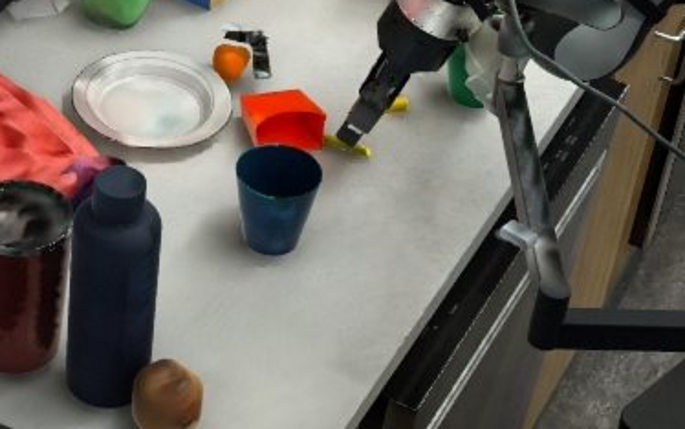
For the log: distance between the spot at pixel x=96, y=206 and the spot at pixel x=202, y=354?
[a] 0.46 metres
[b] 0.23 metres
[b] 0.23 metres
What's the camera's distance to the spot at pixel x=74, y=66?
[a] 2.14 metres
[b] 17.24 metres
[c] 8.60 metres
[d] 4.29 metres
[a] 2.14 metres
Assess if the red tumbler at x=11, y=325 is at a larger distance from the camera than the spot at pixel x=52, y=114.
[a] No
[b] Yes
[a] No
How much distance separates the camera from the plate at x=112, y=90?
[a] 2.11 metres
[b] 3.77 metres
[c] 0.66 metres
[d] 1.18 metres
[a] 2.11 metres
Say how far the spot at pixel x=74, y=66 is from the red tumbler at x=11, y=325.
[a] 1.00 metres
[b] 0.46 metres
[b] 0.46 metres
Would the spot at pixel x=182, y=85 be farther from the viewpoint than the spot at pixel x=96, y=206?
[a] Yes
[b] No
[a] Yes
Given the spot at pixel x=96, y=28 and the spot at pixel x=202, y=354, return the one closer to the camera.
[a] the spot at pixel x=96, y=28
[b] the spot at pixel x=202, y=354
[b] the spot at pixel x=202, y=354
